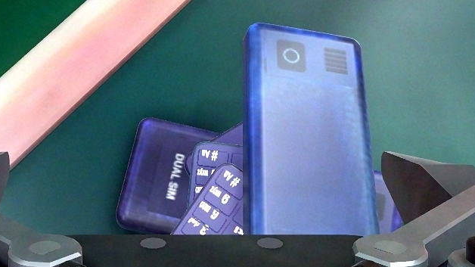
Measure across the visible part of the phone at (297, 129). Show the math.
True size ≈ 5.6 cm
Opposite edges: (242, 129), (369, 129)
Apparent size = 369 − 242 = 127 px
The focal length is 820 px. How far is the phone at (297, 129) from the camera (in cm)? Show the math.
Depth = focal length × true size / apparent size = 820 × 5.6 / 127 = 36.2 cm
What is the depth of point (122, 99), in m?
0.418
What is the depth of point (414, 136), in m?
0.416
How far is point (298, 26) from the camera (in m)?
0.439
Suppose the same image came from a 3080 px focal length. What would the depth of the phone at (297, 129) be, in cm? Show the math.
Depth = focal length × true size / apparent size = 3080 × 5.6 / 127 = 135.8 cm
